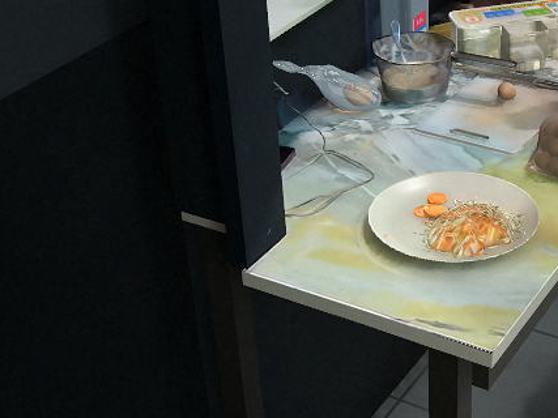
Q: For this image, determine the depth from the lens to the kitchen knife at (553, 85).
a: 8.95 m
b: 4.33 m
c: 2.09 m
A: c
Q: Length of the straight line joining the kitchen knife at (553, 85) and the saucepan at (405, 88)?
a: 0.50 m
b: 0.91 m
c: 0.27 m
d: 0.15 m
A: c
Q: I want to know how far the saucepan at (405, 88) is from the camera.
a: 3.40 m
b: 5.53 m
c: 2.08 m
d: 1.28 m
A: c
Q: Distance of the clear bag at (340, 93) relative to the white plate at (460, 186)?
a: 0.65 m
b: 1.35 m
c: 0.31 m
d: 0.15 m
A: c
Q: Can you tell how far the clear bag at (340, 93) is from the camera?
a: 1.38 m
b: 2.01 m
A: b
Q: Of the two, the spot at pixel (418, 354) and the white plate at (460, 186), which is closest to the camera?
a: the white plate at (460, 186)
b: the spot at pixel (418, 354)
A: a
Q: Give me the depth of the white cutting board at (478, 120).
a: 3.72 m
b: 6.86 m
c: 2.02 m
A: c
